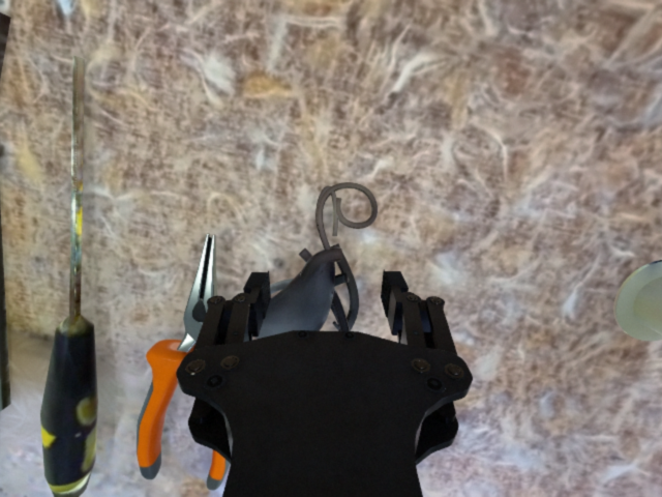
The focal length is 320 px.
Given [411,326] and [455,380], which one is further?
[411,326]

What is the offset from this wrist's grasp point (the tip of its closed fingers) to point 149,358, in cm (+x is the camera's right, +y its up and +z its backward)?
(-10.4, -4.6, -1.7)

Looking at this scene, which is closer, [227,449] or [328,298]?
[227,449]

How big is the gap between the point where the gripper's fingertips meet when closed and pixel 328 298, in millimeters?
10

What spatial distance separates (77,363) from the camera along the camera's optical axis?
0.602 feet

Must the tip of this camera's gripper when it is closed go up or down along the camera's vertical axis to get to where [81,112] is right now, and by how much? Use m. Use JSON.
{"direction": "up", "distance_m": 0.090}

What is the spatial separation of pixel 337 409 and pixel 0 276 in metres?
0.227

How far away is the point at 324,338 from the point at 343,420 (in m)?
0.032

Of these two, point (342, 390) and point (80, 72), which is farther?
point (80, 72)

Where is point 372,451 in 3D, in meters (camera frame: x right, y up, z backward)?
(0.010, -0.048, -0.075)

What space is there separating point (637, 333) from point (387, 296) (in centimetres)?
17.3

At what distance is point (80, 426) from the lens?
19.2 cm

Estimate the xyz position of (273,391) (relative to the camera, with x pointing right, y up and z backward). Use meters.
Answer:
(-0.016, -0.040, -0.089)

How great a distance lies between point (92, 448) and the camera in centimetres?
20.7

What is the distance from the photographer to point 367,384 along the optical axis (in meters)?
0.092

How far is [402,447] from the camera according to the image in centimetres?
7.6

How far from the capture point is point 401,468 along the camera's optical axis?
71 millimetres

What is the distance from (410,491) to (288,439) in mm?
29

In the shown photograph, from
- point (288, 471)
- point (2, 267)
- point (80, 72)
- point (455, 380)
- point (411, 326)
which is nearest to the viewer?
point (288, 471)

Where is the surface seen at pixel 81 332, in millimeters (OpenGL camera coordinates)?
(-145, -49, -182)

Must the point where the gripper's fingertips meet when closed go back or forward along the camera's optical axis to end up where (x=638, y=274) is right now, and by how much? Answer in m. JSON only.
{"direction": "forward", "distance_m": 0.021}

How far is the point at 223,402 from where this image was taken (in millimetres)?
86

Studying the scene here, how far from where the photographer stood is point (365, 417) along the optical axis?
8.3 cm

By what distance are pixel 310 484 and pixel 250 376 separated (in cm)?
3.5

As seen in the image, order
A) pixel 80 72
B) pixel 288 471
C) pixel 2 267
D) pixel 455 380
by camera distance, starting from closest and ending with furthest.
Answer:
pixel 288 471 → pixel 455 380 → pixel 80 72 → pixel 2 267

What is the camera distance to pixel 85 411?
19.2 centimetres

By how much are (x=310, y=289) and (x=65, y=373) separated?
5.95 inches
